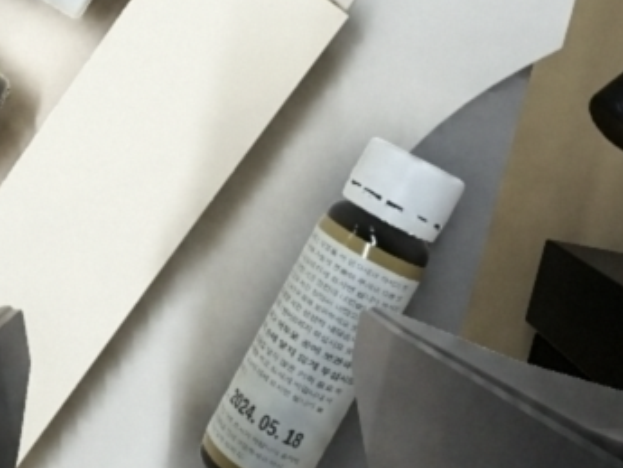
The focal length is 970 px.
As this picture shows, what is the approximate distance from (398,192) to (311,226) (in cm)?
2.8

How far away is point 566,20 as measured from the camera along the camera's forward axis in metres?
0.212

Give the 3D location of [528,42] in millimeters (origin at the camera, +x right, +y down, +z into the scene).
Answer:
(45, -41, 211)

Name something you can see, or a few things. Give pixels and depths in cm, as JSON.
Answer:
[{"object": "small bottle", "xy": [324, 304], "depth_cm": 19.5}]

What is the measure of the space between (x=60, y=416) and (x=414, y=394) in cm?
13.4

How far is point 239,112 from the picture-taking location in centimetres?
18.0

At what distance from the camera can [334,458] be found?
0.752ft

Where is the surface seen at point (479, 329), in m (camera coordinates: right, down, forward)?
(0.167, 0.095, 1.021)

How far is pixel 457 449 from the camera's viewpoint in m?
0.088

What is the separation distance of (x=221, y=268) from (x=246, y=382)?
1.02 inches

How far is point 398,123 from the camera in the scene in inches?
8.31

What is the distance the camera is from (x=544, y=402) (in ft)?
0.243

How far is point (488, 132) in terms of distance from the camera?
22.2cm

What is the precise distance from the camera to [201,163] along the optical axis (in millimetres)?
181
